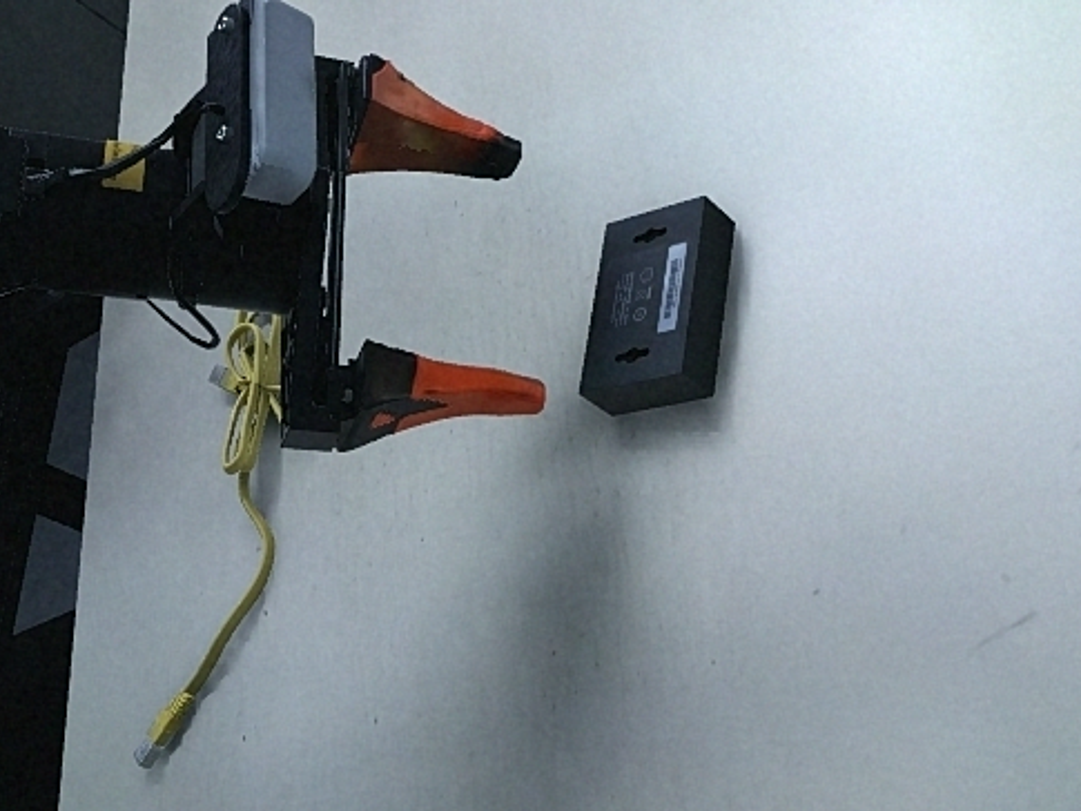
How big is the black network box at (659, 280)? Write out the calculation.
True size ≈ 8.7 cm
Opposite edges: (644, 409), (669, 205)
Size in the image = √((669 − 644)² + (409 − 205)²) = 206 px
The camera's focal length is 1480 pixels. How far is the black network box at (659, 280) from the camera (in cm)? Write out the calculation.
Distance = focal length × true size ÷ size in the image = 1480 × 8.7 ÷ 206 = 62.5 cm
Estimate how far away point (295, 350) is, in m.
0.542
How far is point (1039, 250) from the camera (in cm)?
52.6
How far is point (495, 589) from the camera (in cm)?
62.7
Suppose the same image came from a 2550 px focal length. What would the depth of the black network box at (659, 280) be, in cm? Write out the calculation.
Distance = focal length × true size ÷ size in the image = 2550 × 8.7 ÷ 206 = 107.7 cm
